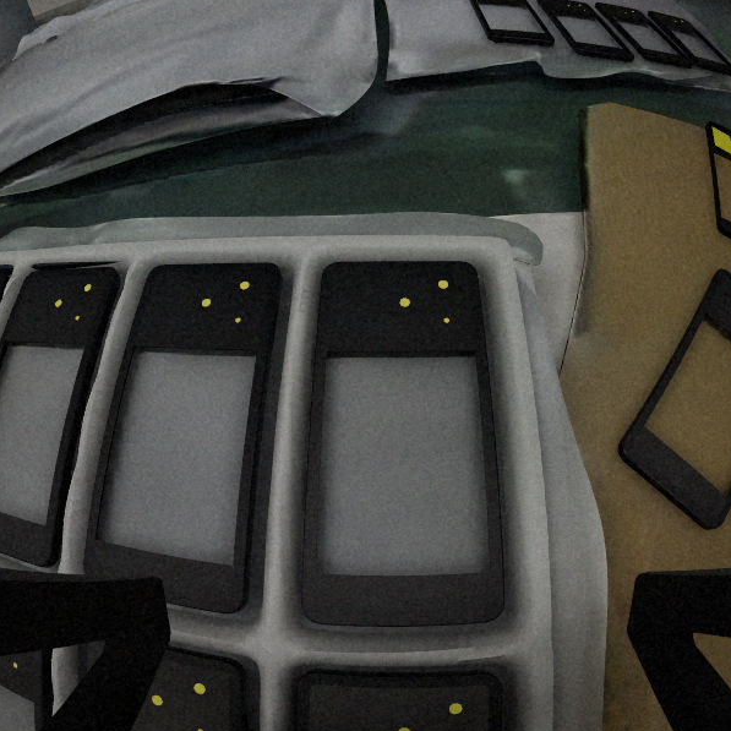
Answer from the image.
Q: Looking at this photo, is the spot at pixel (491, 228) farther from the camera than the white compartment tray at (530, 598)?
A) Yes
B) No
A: A
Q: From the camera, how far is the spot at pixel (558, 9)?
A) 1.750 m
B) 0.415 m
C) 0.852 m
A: B
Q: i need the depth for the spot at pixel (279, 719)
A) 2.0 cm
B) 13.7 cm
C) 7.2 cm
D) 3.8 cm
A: B
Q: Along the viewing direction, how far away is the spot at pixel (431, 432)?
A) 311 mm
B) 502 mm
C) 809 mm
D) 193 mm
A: D
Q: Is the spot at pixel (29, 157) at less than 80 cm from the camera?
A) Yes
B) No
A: A
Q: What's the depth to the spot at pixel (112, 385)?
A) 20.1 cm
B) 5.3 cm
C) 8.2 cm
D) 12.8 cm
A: A
